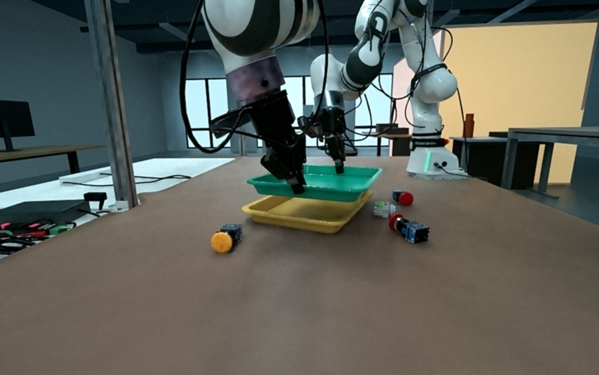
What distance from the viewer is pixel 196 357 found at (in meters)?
0.307

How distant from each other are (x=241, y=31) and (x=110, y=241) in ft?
1.688

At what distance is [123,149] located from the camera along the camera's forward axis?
80.3 cm

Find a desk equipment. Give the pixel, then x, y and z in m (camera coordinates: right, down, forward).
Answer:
(48, 214), at (-0.613, 0.065, 0.723)

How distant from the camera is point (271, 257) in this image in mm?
528

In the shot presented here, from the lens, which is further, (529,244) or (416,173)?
(416,173)

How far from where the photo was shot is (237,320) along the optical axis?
14.27 inches

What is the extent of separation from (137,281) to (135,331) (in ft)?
0.415

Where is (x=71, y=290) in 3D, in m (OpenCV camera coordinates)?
(-0.334, 0.151, 0.432)

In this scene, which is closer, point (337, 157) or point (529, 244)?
point (529, 244)

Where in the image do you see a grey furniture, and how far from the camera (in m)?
[570,135], 1.303 m

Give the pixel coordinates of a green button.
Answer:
(381,212)

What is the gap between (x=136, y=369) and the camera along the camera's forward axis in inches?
11.51

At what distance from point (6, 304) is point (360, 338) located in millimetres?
469

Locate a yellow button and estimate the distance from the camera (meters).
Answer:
(223, 242), 0.541 meters

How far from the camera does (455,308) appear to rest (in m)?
0.378

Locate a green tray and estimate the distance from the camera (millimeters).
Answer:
(350, 184), 718 millimeters

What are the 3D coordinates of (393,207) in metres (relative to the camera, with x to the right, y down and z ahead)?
(0.233, 0.048, 0.728)

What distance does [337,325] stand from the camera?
1.150ft

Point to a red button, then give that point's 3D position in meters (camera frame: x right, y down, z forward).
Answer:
(405, 196), at (0.291, 0.025, 0.816)

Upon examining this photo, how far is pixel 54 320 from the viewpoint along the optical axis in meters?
0.367

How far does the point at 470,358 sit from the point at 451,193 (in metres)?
0.753

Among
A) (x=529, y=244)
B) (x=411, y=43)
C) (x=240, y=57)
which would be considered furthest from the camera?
(x=411, y=43)
